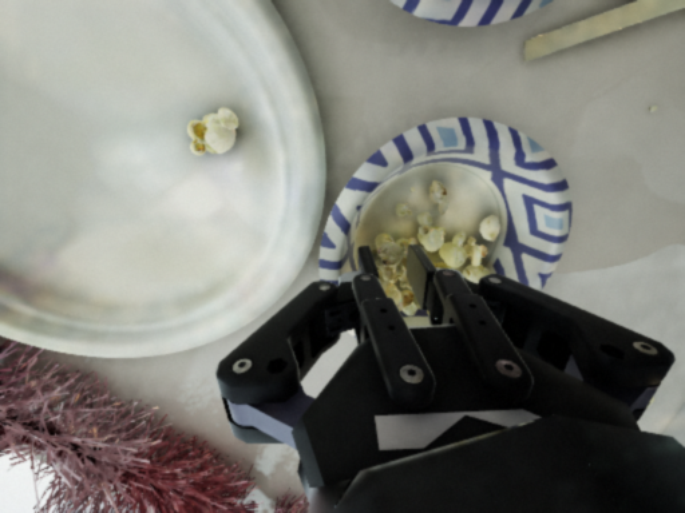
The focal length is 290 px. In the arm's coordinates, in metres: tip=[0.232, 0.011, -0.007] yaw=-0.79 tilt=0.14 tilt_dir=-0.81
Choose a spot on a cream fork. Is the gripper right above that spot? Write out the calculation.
Cream fork: pixel (633, 14)
Where the gripper would land: (378, 246)
Gap right in the picture ≈ 0.134 m
Gap up in the picture ≈ 0.123 m
Picture right, in the arm's axes = (cos(yaw), sin(yaw)) = (cos(-0.79), sin(-0.79)) = (0.704, -0.710)
Picture up, in the arm's axes = (-sin(yaw), cos(yaw)) = (0.710, 0.704)
Move = gap right · picture right + gap up · picture up = 0.134 · (0.704, -0.710) + 0.123 · (0.710, 0.704) = (0.182, -0.009) m
Goal = tip + move = (0.232, 0.011) + (0.182, -0.009) = (0.414, 0.002) m
Distance to move = √(0.182² + (-0.009)²) = 0.182 m
Lined up (within 0.02 m)? 0.182 ≥ 0.02, so no
